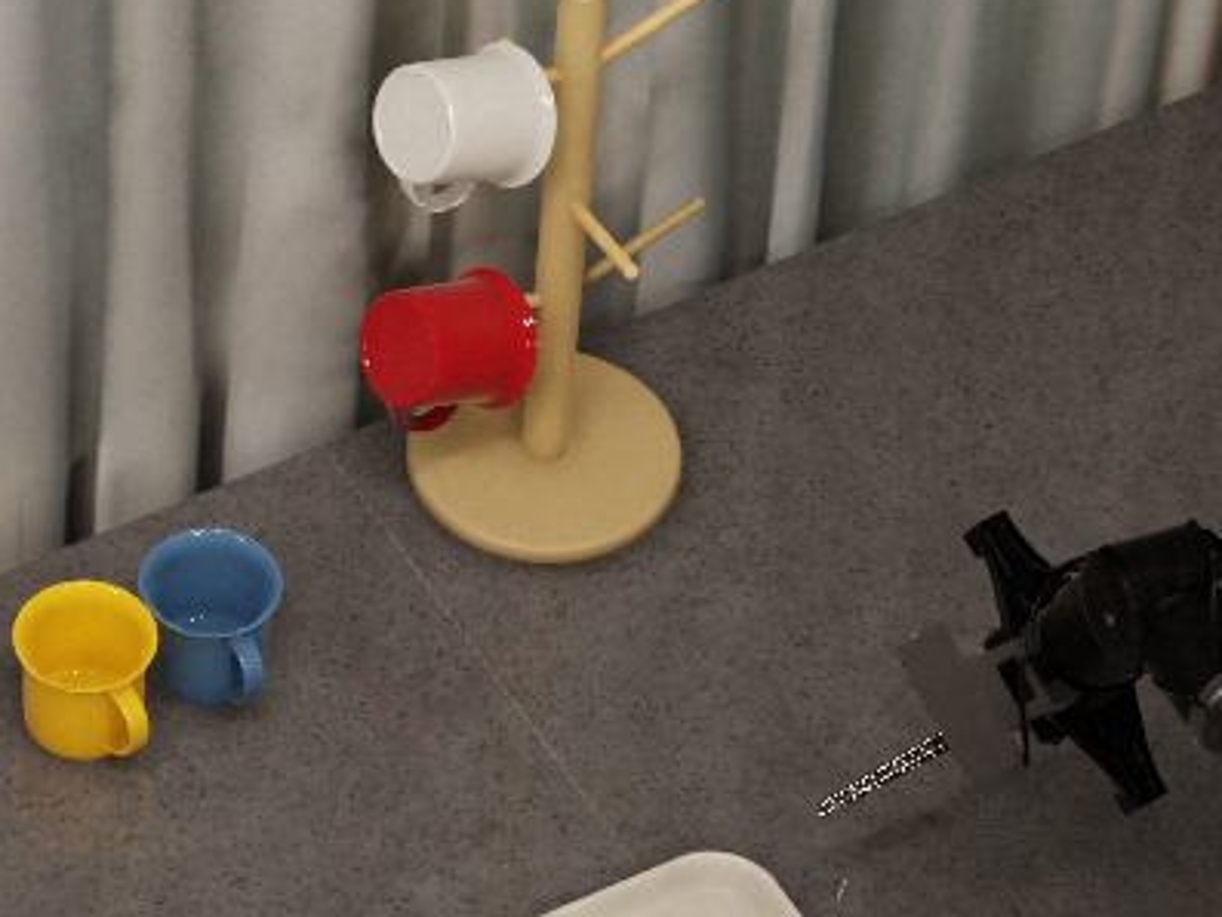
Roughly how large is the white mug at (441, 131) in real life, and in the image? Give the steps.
True span ~ 9.5 cm
Endpoints: (379, 152), (553, 96)
Span in the image = sqrt((553 - 379)**2 + (152 - 96)**2) = 183 px
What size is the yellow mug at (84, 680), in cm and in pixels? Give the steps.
True span ~ 9.4 cm
Endpoints: (84, 582), (84, 760)
Span in the image = 760 - 582 = 178 px
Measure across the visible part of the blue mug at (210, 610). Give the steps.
True span ~ 9.5 cm
Endpoints: (210, 526), (210, 704)
Span in the image = 704 - 526 = 178 px
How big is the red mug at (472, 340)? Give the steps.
True span ~ 9.4 cm
Endpoints: (366, 375), (535, 321)
Span in the image = sqrt((535 - 366)**2 + (375 - 321)**2) = 177 px
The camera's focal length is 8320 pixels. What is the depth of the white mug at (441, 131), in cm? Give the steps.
Depth = focal length * true span / span in the image = 8320 * 9.5 / 183 = 431.9 cm
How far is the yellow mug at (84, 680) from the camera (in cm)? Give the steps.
Depth = focal length * true span / span in the image = 8320 * 9.4 / 178 = 439.4 cm
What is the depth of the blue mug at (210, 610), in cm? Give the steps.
Depth = focal length * true span / span in the image = 8320 * 9.5 / 178 = 444.0 cm
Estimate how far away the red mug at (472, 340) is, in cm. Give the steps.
Depth = focal length * true span / span in the image = 8320 * 9.4 / 177 = 441.9 cm
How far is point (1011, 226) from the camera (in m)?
4.69
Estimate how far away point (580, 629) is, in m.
4.48
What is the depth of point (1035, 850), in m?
4.38
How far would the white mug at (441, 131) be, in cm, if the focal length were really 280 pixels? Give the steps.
Depth = focal length * true span / span in the image = 280 * 9.5 / 183 = 14.5 cm
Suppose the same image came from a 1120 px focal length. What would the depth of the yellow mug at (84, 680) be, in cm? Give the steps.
Depth = focal length * true span / span in the image = 1120 * 9.4 / 178 = 59.1 cm
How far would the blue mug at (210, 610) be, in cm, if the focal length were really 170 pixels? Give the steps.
Depth = focal length * true span / span in the image = 170 * 9.5 / 178 = 9.1 cm
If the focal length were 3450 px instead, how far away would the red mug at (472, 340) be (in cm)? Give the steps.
Depth = focal length * true span / span in the image = 3450 * 9.4 / 177 = 183.2 cm
